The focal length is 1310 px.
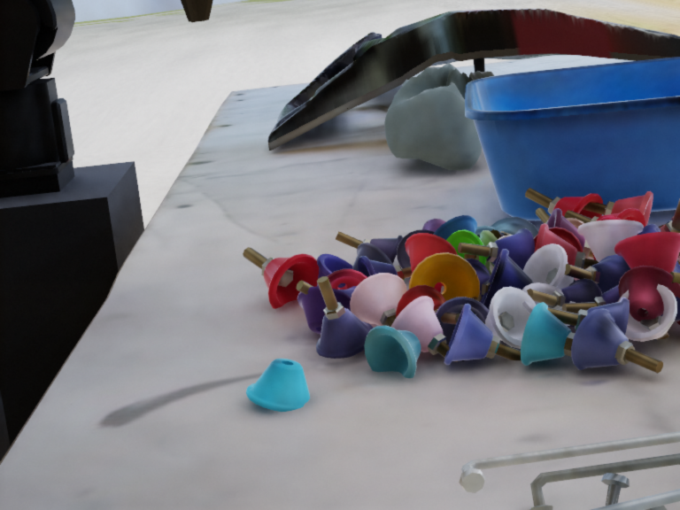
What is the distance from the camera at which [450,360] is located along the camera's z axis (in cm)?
44.2

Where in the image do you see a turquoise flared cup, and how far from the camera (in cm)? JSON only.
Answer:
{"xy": [539, 336], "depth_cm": 43.2}

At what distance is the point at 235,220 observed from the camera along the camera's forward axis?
72.1 centimetres

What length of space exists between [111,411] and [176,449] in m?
0.049

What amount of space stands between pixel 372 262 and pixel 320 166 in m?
0.338

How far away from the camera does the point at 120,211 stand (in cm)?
89.6

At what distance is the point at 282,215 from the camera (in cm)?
72.2

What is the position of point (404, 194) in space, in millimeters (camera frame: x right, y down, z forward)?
(37, -34, 743)

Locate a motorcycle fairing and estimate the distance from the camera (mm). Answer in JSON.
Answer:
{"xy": [523, 29], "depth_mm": 1003}

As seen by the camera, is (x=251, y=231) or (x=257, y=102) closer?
(x=251, y=231)

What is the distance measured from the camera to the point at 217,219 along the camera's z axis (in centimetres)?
73.1

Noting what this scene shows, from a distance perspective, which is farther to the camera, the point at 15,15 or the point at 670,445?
the point at 15,15

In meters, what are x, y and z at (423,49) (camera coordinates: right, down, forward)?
(0.063, -0.155, 0.985)

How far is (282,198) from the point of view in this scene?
2.522ft

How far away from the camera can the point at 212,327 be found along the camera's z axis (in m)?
0.524

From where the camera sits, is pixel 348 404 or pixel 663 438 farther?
pixel 348 404

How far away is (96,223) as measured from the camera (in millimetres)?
851

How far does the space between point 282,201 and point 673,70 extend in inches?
9.23

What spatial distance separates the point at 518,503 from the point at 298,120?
0.640 metres
